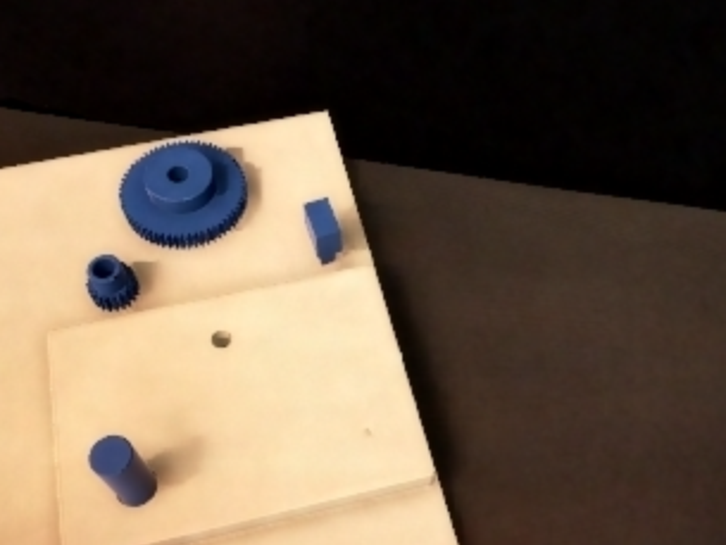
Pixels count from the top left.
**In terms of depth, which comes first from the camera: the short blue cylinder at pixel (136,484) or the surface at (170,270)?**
Looks like the short blue cylinder at pixel (136,484).

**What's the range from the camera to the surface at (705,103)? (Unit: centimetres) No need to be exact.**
About 92 cm from the camera.

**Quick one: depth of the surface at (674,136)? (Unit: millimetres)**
The camera is 977 mm from the surface at (674,136).

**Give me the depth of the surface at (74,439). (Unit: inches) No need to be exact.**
Roughly 13 in from the viewpoint.

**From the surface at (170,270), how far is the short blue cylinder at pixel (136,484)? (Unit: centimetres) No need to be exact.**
The distance is about 12 cm.

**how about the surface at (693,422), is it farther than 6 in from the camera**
yes

